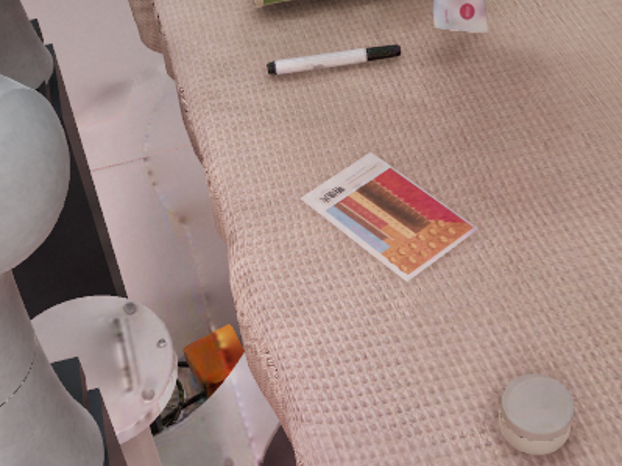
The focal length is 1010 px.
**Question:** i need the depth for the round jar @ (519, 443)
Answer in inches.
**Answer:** about 30.0 in

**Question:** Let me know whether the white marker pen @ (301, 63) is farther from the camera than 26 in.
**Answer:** yes

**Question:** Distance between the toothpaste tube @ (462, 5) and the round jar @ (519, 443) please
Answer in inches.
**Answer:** about 18.5 in

